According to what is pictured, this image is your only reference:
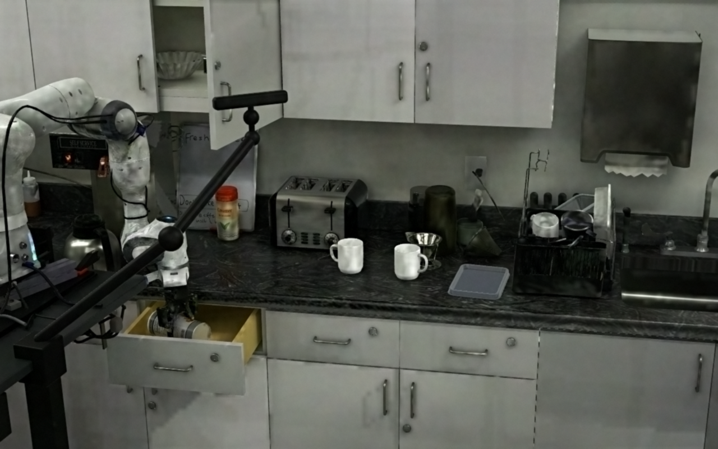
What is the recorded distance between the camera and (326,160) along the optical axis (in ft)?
12.028

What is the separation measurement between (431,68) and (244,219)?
89.7cm

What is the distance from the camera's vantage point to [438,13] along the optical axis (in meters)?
3.106

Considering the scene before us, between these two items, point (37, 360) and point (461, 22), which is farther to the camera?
point (461, 22)

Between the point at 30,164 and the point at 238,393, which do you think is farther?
the point at 30,164

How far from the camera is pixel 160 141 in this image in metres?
3.487

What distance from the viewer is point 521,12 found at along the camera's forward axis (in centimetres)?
306.2

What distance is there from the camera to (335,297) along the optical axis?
3158 mm

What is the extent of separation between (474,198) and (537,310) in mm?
598

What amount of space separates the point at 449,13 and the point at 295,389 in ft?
3.917

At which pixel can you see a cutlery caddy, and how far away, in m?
(535, 270), 3.131 m

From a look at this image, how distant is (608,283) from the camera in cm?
316.5

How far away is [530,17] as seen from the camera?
3.063 m

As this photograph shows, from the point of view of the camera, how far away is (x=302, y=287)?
323.0 centimetres

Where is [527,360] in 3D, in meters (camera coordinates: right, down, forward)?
(0.478, 0.387, 3.107)

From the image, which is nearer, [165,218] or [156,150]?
[165,218]

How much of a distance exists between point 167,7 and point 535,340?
5.291 ft

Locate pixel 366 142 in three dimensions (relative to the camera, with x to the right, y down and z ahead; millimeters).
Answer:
(25, -272, 3618)
